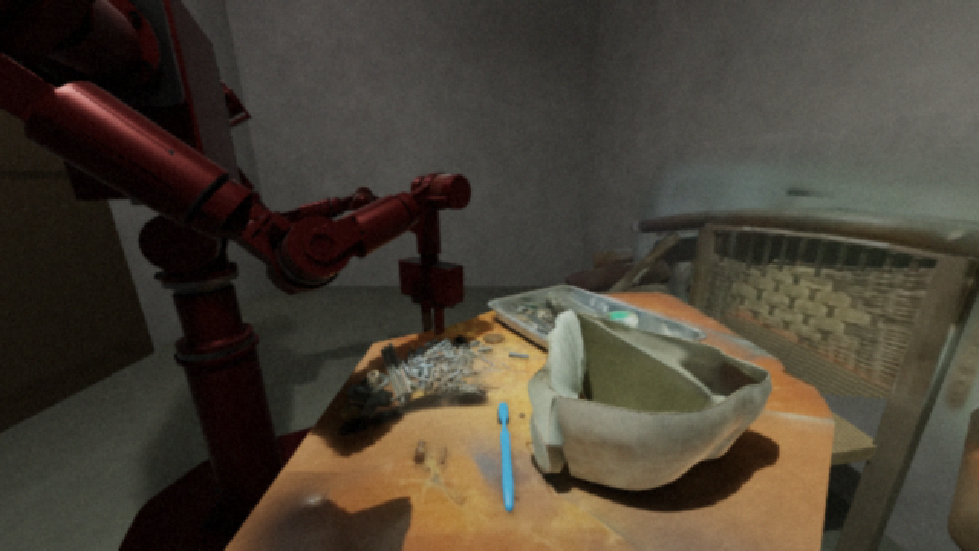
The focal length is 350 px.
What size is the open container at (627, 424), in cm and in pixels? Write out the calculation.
Actual size ~ 26.7 cm
Opposite edges: (528, 383), (738, 436)
Apparent size = sqrt((738 - 528)**2 + (436 - 383)**2) = 217 px
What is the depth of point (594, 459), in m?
0.39
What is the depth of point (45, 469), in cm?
131.3
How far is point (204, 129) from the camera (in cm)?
57.4
